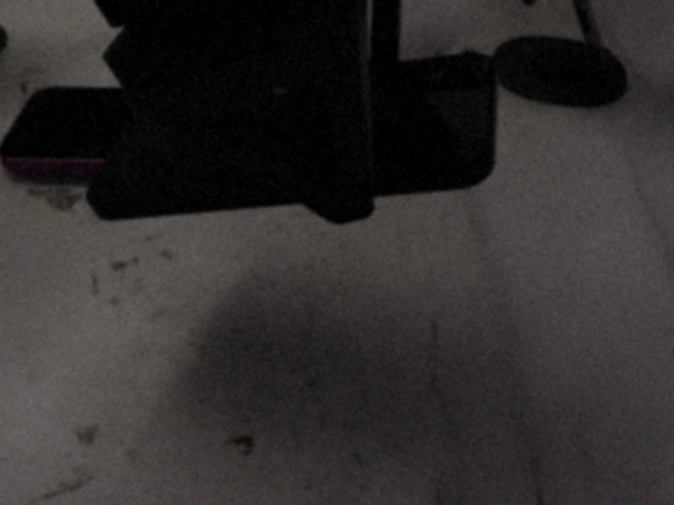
### How far does the camera sit from the black phone located at (409, 153)? I need it in centimetres. Leave out the unit.
25.0

### Of the dark round phone stand located at (594, 81) and the spot at (118, 267), which lies nearer to the camera?
spot at (118, 267)

### How much more distant from the viewpoint is the spot at (72, 85) than the spot at (157, 398)? I need it in centimetres. Leave out the unit.
16.0

### depth from camera for the spot at (157, 7)
I need it in centimetres. Leave out the unit.
20.0

### What depth does the camera see the spot at (132, 463) at? I need it in centimetres. Leave out the unit.
27.5

### Would you say the spot at (65, 281) is behind the spot at (14, 146), depth-wise, from the camera's view?
Nope

